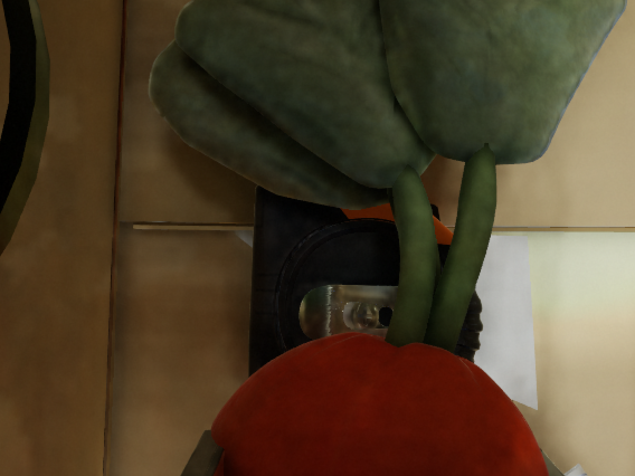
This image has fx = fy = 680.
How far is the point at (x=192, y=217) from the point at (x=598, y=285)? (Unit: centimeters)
Approximately 13.8 centimetres.

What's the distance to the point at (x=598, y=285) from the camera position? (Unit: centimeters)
Close to 22.4 centimetres.

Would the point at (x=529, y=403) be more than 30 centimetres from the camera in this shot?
No

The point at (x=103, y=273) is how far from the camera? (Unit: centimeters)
It's 22.5 centimetres away.

